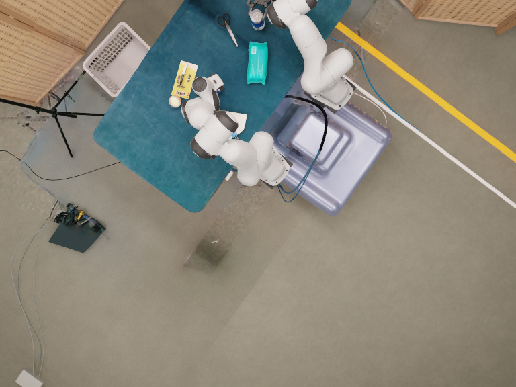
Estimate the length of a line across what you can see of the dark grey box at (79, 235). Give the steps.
Physical size ≈ 25.5 cm
Edges: (61, 222), (91, 244)
Size in the image = sqrt((91 - 61)^2 + (244 - 222)^2) = 37 px
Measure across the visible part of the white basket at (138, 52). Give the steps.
Physical size ≈ 38.7 cm
Edges: (97, 82), (139, 36)
Size in the image = sqrt((139 - 97)^2 + (82 - 36)^2) = 62 px
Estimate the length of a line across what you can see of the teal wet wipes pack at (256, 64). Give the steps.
Physical size ≈ 20.2 cm
Edges: (256, 83), (258, 43)
Size in the image = sqrt((258 - 256)^2 + (83 - 43)^2) = 40 px
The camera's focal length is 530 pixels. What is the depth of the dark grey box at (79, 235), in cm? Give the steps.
Distance from the camera = focal length * physical size / size in the image = 530 * 25.5 / 37 = 365.3 cm
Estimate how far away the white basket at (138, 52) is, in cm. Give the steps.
Distance from the camera = focal length * physical size / size in the image = 530 * 38.7 / 62 = 330.8 cm
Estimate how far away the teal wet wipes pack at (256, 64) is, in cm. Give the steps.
Distance from the camera = focal length * physical size / size in the image = 530 * 20.2 / 40 = 267.6 cm
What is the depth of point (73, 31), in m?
3.264
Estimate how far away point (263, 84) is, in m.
2.733
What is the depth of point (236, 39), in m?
2.732
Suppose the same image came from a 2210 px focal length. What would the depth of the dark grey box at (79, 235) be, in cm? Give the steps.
Distance from the camera = focal length * physical size / size in the image = 2210 * 25.5 / 37 = 1523.1 cm
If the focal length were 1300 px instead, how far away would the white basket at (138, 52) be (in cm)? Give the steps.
Distance from the camera = focal length * physical size / size in the image = 1300 * 38.7 / 62 = 811.5 cm
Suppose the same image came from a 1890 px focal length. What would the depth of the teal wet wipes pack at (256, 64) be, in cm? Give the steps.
Distance from the camera = focal length * physical size / size in the image = 1890 * 20.2 / 40 = 954.5 cm
